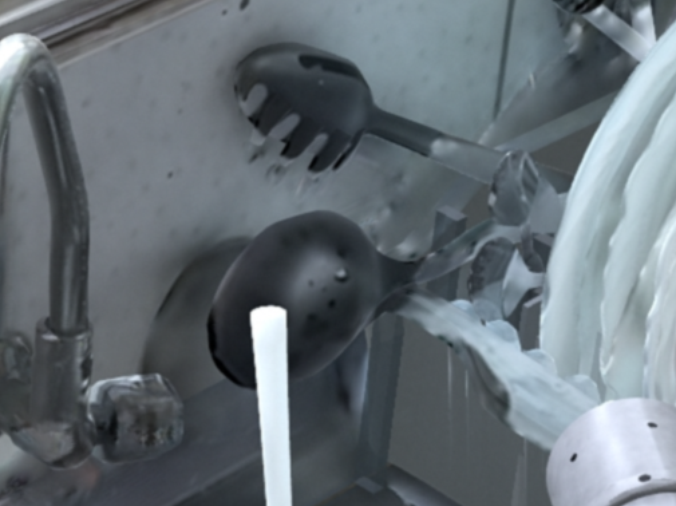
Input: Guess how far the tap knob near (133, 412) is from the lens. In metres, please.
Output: Approx. 1.50 m
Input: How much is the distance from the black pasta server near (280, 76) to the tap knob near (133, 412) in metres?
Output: Approx. 0.16 m
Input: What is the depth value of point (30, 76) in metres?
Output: Approx. 1.32 m
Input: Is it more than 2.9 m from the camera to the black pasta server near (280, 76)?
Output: No
